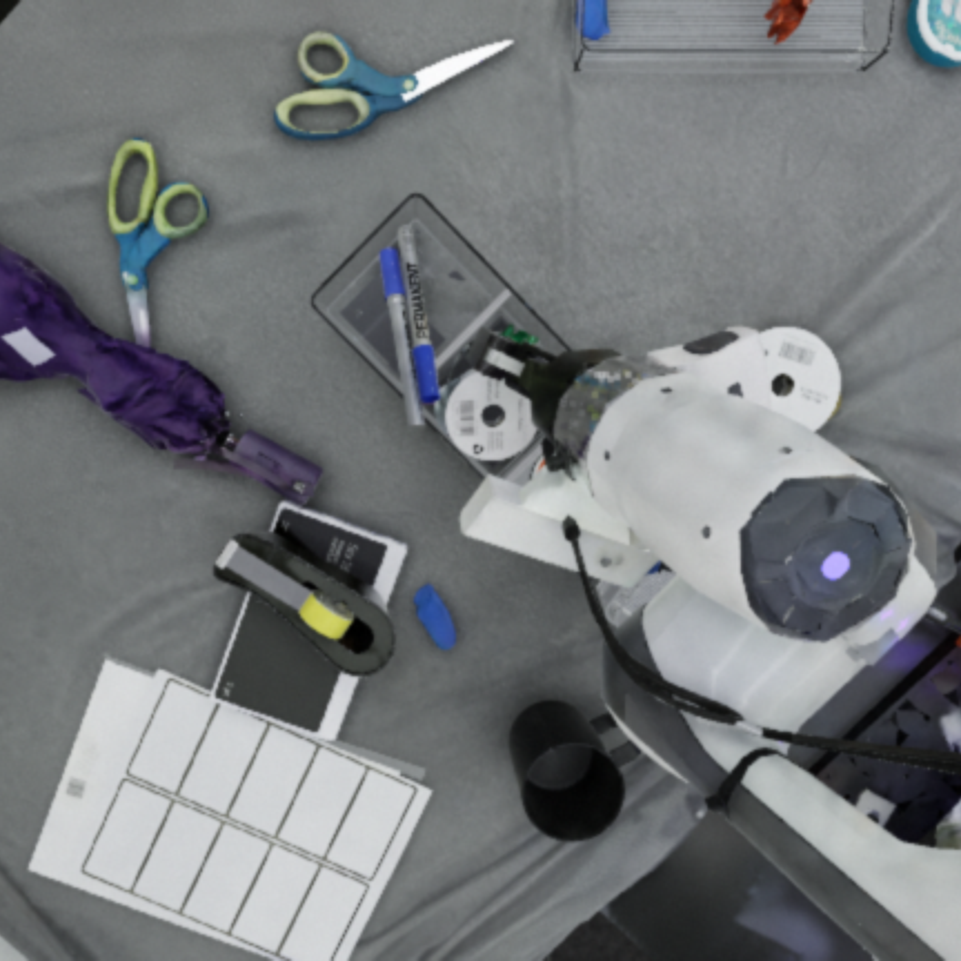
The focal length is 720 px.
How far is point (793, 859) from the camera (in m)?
0.281
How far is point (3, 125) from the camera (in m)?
0.620
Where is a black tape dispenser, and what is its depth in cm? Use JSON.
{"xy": [292, 581], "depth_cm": 59.1}
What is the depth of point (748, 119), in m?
0.630
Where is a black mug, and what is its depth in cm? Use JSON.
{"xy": [581, 779], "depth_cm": 64.9}
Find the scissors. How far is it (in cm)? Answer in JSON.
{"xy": [383, 96], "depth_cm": 61.4}
